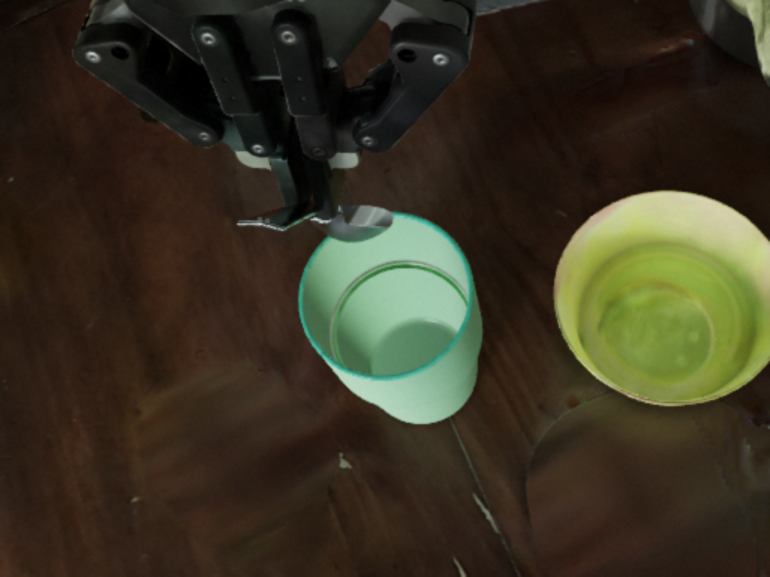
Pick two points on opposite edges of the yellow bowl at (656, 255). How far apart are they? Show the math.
Physical size ~ 11.8 cm
Edge pixels: (662, 190), (662, 404)
Apparent size = 404 - 190 = 214 px
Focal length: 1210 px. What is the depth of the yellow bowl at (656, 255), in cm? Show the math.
Distance = focal length * physical size / apparent size = 1210 * 11.8 / 214 = 66.7 cm
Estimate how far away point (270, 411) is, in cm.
71.7
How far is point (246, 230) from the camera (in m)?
0.77
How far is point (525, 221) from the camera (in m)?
0.72
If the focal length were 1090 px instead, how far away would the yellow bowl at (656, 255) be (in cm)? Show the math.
Distance = focal length * physical size / apparent size = 1090 * 11.8 / 214 = 60.1 cm
